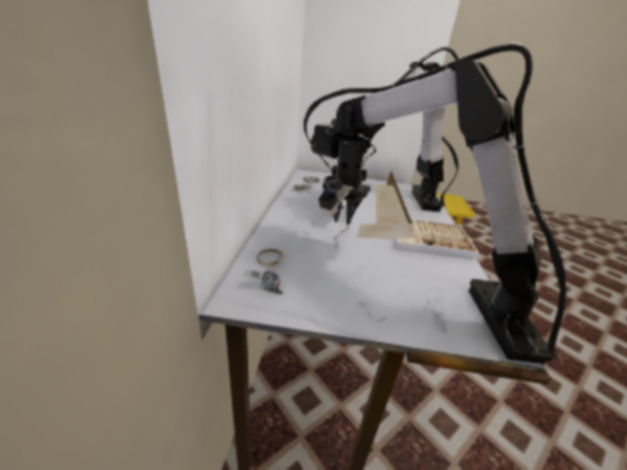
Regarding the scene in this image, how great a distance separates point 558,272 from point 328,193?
40.5cm

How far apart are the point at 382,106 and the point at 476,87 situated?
0.168 meters

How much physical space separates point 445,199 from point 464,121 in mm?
2014

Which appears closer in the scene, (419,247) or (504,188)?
(504,188)

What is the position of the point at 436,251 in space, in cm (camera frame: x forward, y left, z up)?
(77.8, -33.0, -4.5)

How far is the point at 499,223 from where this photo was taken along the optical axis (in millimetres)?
501

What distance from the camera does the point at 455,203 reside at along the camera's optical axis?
7.360ft

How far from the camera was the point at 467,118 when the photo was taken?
46.1 cm

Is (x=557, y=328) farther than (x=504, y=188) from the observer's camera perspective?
No

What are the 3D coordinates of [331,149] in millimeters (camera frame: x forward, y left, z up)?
(669, -41, 196)

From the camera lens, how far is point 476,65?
0.434 metres

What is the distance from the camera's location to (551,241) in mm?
442

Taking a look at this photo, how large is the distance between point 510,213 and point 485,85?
207mm

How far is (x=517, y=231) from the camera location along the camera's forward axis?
487 millimetres

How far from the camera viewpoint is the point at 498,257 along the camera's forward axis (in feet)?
1.688

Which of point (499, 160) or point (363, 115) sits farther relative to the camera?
point (363, 115)

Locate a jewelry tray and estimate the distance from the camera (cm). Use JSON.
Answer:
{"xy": [457, 238], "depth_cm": 84.7}

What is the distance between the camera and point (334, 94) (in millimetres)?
587
